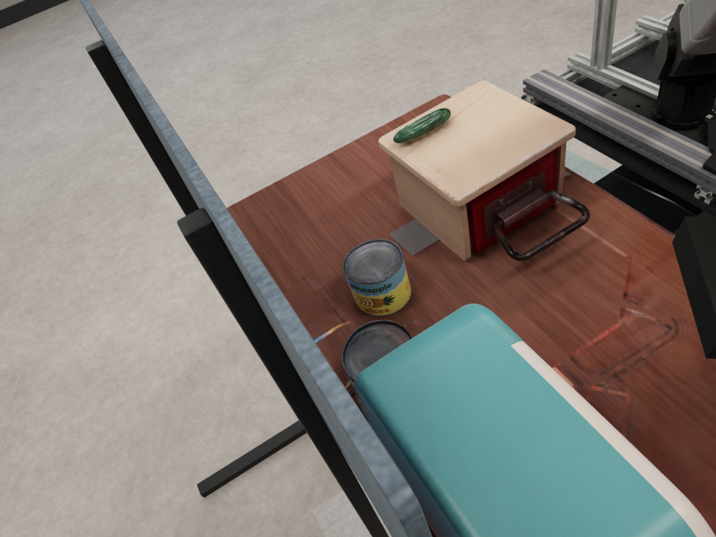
* **the spot at pixel 156,302 vs the spot at pixel 411,345 depth delta:** 130.5 cm.
* **Distance (the light wooden box at 508,133, the green cucumber at 423,125):** 9.1 cm.
* **depth to the light wooden box at 508,133:** 59.7 cm.
* **farther from viewpoint the spot at pixel 105,287 vs the green cucumber at 423,125:** The spot at pixel 105,287.
* **closer to camera (the spot at pixel 258,526 vs the spot at pixel 620,471):** The spot at pixel 620,471.
* **the spot at pixel 327,165 camera range:** 81.4 cm.
